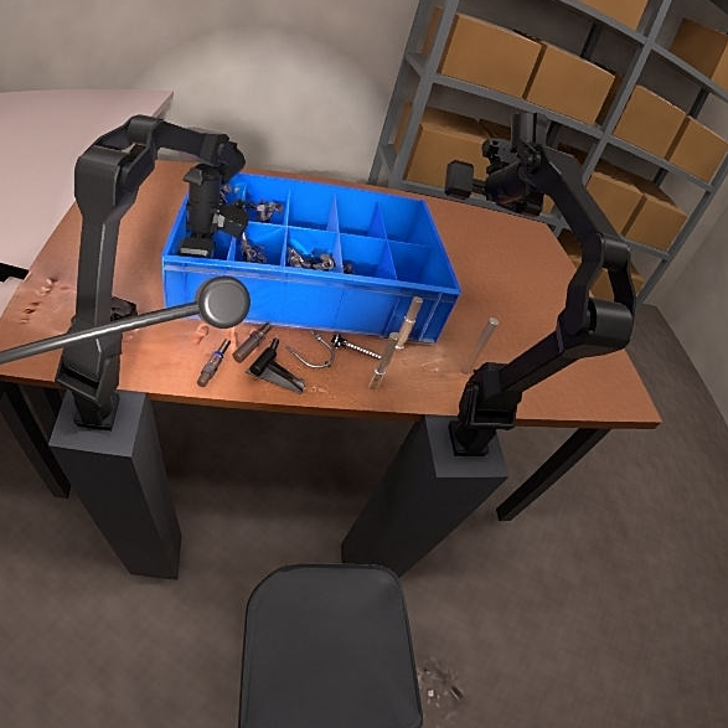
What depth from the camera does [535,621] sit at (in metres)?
1.312

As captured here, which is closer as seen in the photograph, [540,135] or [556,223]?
[540,135]

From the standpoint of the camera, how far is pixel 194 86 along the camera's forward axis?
1.667 m

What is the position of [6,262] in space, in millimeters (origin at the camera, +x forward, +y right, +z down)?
(808, -788, -221)

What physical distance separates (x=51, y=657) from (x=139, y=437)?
2.816ft

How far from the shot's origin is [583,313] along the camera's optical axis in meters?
0.470

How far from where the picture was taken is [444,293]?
85.6 cm

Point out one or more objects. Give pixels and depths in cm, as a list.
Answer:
- black chair [298, 620]: 80.5 cm

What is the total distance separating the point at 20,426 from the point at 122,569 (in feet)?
1.675

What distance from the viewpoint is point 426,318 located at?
900mm

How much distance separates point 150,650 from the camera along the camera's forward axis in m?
1.004

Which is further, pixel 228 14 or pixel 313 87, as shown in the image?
pixel 313 87

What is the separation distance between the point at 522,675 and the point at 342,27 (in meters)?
2.424

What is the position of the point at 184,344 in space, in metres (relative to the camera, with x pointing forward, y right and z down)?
(0.793, -0.320, -0.034)

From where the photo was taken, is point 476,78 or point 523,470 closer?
point 476,78

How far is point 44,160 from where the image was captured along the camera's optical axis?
3.620 feet

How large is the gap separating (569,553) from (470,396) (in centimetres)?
118.3

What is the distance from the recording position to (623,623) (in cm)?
135.0
